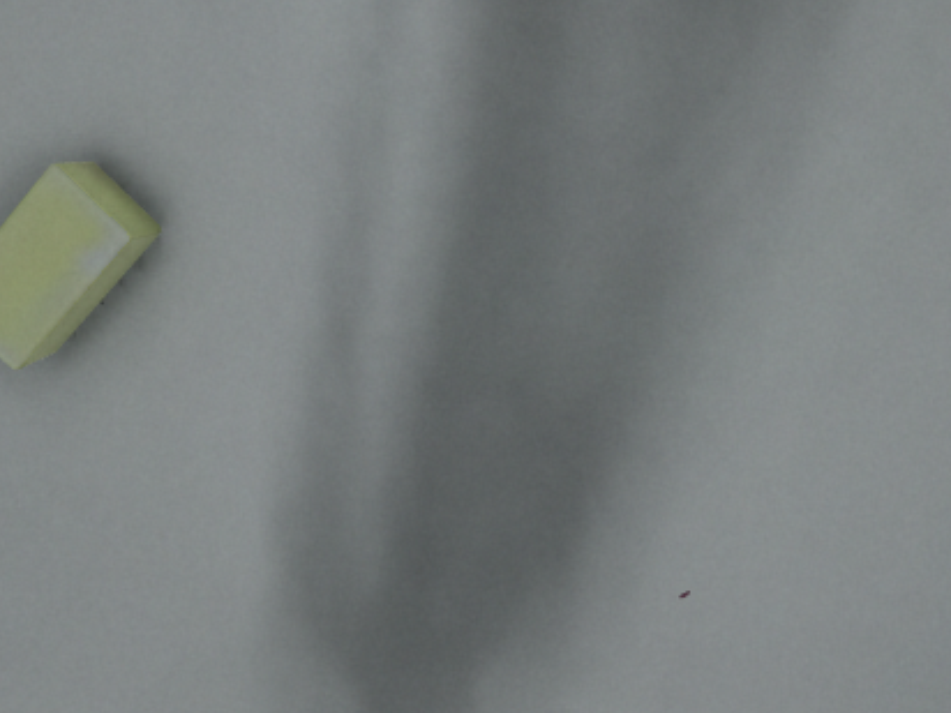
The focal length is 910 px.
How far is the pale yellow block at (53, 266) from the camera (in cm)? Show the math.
Actual size ≈ 2.5 cm
Opposite edges: (4, 223), (97, 304)
Size in the image = sqrt((97 - 4)^2 + (304 - 223)^2) = 123 px
Depth = focal length * actual size / size in the image = 910 * 2.5 / 123 = 18.5 cm
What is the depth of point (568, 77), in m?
0.185
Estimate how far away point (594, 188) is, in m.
0.191
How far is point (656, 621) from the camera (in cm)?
21.9
